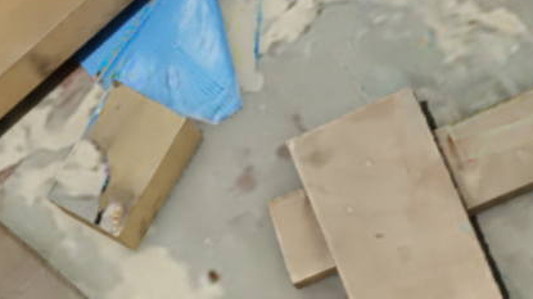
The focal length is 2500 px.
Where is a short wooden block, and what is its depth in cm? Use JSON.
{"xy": [120, 166], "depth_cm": 141.8}
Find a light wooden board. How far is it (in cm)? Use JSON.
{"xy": [351, 211], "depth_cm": 137.6}
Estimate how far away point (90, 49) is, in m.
1.488
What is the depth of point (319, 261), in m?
1.389
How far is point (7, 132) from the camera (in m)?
1.487
